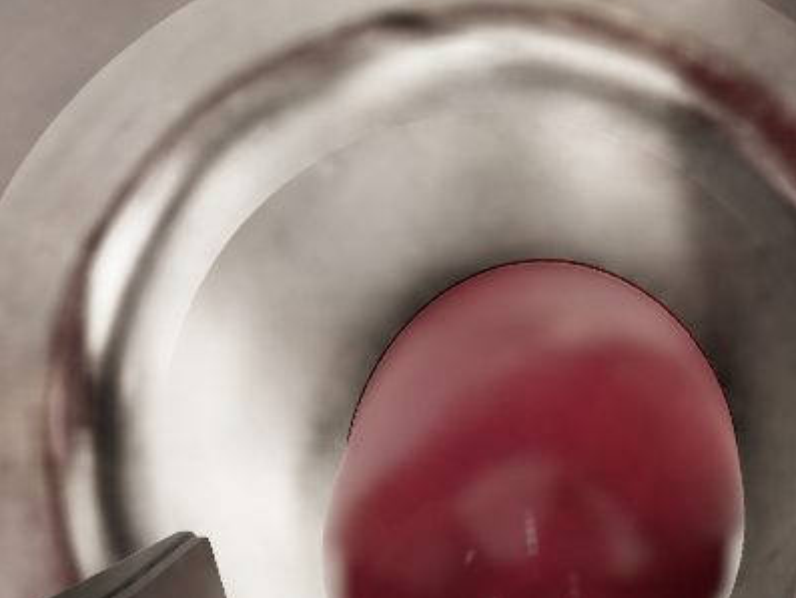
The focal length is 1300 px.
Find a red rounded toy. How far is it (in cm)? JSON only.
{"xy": [480, 578], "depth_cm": 9.0}
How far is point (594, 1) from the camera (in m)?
0.124
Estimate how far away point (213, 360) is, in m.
0.133
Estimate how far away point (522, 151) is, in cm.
13.0
